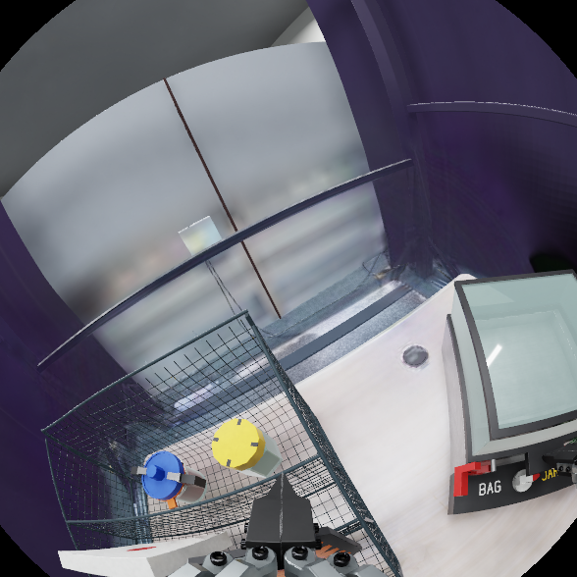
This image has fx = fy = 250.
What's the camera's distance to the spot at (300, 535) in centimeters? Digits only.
5.7
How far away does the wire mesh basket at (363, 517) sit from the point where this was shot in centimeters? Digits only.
12.8
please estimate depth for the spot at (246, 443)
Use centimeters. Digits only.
23.7
